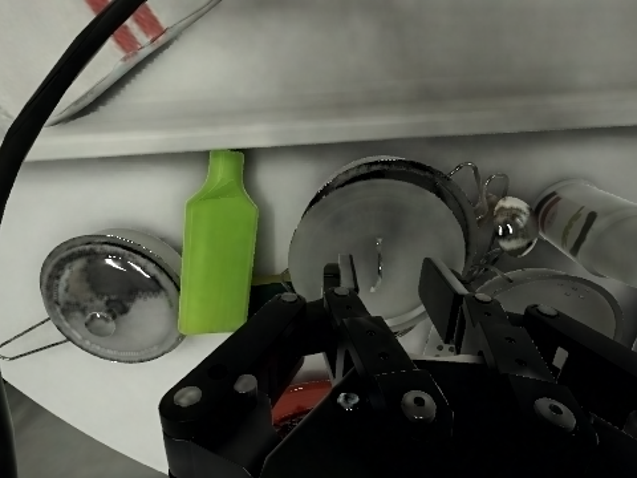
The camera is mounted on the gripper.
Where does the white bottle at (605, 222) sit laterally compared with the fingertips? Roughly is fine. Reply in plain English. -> Compared with the fingertips, the white bottle at (605, 222) sits off to the side by 0.11 metres to the right.
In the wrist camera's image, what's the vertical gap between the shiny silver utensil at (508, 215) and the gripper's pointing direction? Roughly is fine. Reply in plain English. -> In the tool frame, the up-or-down offset from the tool line to the shiny silver utensil at (508, 215) is 0.02 metres up.
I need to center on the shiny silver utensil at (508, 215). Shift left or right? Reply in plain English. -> For alignment with the shiny silver utensil at (508, 215), the direction of travel is right.
